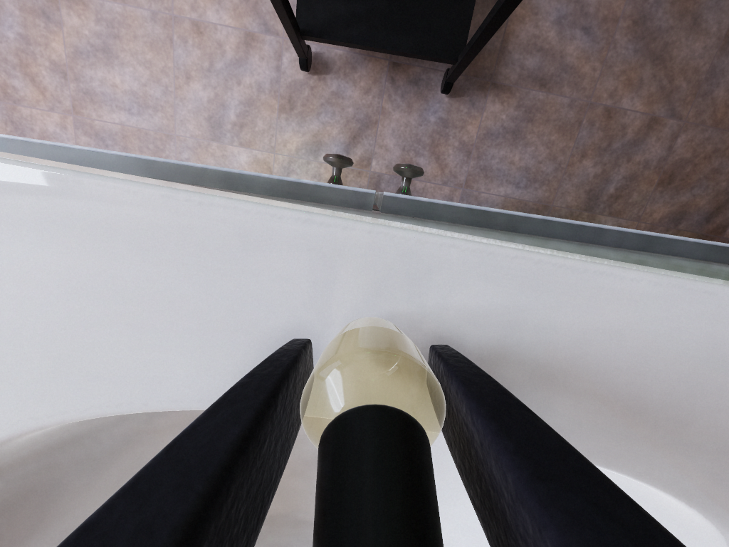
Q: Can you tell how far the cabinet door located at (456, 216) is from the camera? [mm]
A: It's roughly 211 mm from the lens.
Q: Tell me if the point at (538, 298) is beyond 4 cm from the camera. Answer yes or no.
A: yes
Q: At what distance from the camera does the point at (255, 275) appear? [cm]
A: Depth: 8.8 cm.
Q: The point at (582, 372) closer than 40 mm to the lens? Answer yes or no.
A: no
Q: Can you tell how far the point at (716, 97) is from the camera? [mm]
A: Approximately 799 mm.
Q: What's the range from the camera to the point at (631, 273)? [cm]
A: Looks like 8.6 cm.
